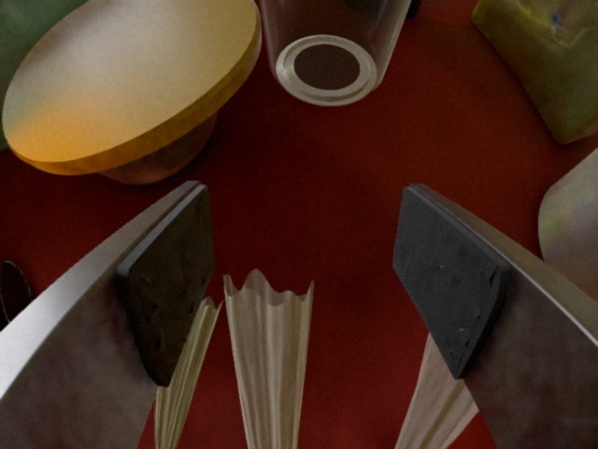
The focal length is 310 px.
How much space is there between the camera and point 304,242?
0.142 metres

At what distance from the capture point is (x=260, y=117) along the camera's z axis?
0.523 ft

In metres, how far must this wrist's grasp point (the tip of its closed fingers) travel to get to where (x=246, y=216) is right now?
0.071

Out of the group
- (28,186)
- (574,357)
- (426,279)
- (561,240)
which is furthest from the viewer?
(28,186)

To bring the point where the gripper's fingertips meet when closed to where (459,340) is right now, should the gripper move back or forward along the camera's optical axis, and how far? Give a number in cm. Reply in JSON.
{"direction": "back", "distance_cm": 3.4}

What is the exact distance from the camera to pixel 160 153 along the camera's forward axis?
0.401 feet

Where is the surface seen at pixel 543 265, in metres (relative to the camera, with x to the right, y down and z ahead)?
(0.036, 0.006, 0.034)

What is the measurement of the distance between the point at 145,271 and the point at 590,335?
0.057 meters

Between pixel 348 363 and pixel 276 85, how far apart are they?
15.3cm

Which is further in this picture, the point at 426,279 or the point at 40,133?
the point at 40,133

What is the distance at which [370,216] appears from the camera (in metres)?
0.145

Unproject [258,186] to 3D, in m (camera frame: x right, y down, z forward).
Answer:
(-0.020, -0.019, 0.149)

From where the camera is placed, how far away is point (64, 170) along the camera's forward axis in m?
0.088

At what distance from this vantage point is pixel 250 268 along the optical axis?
0.457 ft

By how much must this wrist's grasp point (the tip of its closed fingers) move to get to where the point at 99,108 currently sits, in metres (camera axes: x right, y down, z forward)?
(-0.073, -0.042, 0.008)

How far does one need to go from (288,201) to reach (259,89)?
2.83 inches

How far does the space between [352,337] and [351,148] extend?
0.094 metres

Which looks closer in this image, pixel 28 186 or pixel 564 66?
pixel 564 66

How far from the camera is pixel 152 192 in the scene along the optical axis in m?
0.149

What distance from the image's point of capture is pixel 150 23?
0.325 feet

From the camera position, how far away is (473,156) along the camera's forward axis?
154 mm

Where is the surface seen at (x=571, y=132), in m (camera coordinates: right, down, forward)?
(0.183, -0.062, 0.140)

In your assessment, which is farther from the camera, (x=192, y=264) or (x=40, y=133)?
(x=40, y=133)

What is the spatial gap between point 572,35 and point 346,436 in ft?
0.850

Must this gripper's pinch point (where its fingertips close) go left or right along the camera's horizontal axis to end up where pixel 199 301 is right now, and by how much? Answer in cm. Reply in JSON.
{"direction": "left", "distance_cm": 2.5}

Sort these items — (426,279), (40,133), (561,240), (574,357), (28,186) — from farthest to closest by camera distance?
(28,186) > (561,240) > (40,133) > (426,279) > (574,357)
